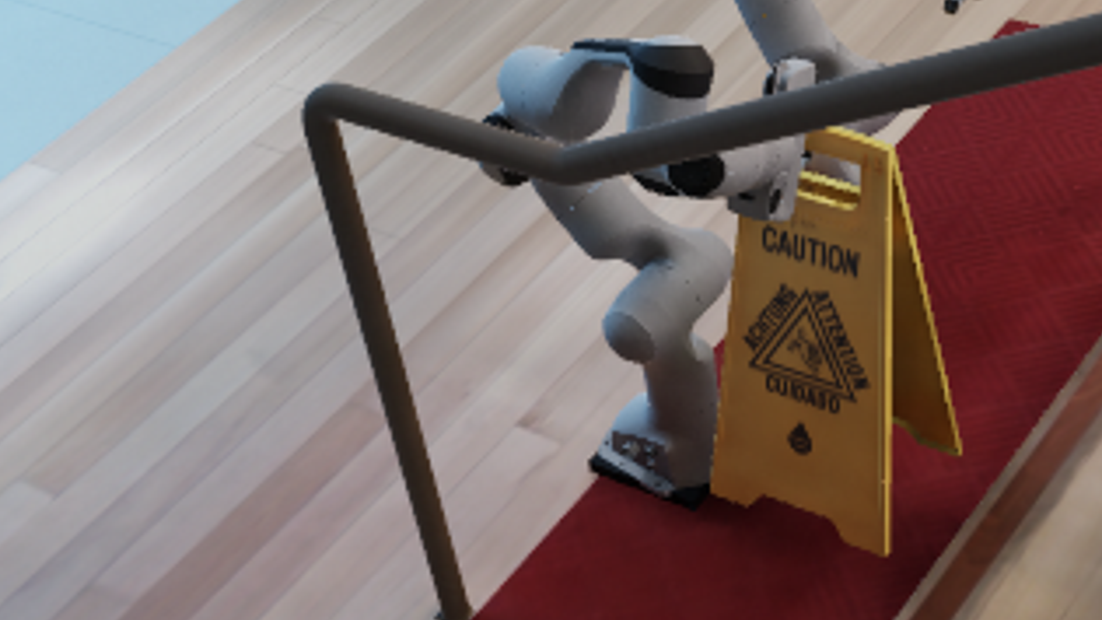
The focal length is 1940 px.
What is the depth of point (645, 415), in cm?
302.7
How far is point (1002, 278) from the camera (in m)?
3.341
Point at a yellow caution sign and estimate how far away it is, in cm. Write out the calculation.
Position in the image: (827, 281)
Edge pixels: (728, 327), (940, 349)
Span in the image = sqrt((940 - 728)^2 + (349 - 327)^2) = 213 px
True span: about 30.3 cm
Distance from the camera = focal length * true span / span in the image = 1940 * 30.3 / 213 = 276.0 cm
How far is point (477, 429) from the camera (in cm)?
326.0
